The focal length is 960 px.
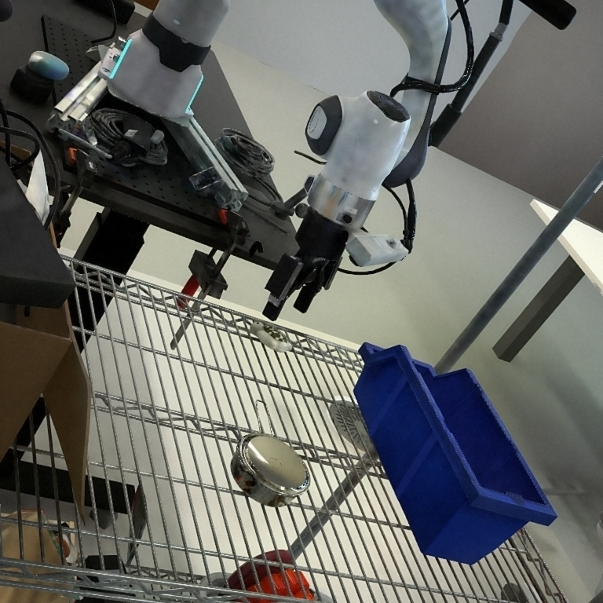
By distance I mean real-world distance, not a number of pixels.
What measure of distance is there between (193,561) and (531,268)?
993mm

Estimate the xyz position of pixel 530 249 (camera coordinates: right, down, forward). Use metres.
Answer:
(0.366, -0.083, 1.533)

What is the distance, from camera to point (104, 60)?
1727mm

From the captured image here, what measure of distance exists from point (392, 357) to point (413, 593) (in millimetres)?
1213

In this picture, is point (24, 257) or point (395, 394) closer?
point (24, 257)

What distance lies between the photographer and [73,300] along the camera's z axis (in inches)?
64.35

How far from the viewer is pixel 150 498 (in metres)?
2.129

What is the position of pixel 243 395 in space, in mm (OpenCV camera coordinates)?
(-160, 261, 2667)

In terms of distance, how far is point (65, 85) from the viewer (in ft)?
5.475

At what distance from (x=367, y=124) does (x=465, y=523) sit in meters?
0.534

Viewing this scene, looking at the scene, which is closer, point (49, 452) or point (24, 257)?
point (24, 257)

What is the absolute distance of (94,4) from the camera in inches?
83.15

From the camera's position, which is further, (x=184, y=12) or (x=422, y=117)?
(x=184, y=12)

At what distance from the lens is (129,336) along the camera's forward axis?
2584mm

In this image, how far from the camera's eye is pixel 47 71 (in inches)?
61.08

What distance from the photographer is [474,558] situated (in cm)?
125.3

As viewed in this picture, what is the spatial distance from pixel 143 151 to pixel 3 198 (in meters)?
0.698
